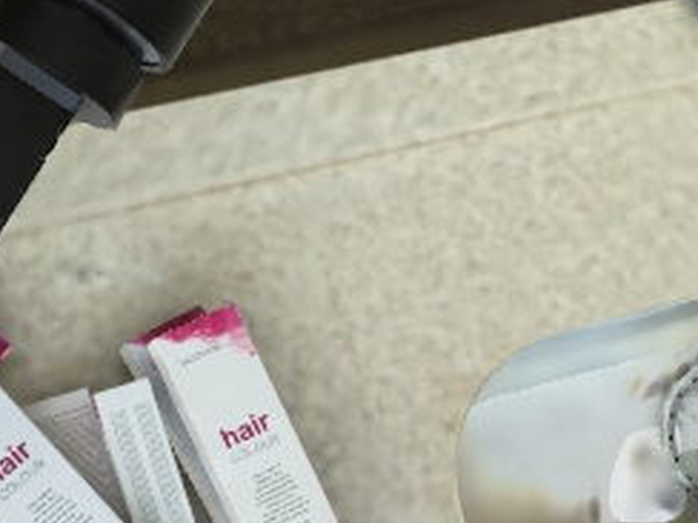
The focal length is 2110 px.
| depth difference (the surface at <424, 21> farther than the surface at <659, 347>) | 779 millimetres |
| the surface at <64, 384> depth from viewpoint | 1136 millimetres |
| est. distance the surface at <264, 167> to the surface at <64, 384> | 162 millimetres |
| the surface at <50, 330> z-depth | 1139 millimetres |
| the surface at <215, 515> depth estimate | 1122 millimetres |
